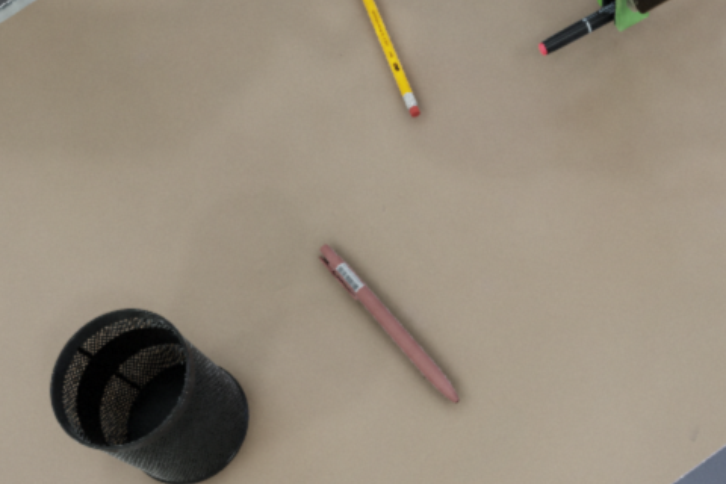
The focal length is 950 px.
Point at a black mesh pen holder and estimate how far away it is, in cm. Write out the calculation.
Pixel: (167, 445)
Endpoints: (62, 350), (243, 441)
Apparent size = √((243 - 62)² + (441 - 350)²) = 203 px
Physical size ≈ 12.4 cm
Distance = focal length × physical size / apparent size = 950 × 12.4 / 203 = 58.0 cm
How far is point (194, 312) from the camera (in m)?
0.645
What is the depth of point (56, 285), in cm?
67.1
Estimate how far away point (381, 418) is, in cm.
59.8
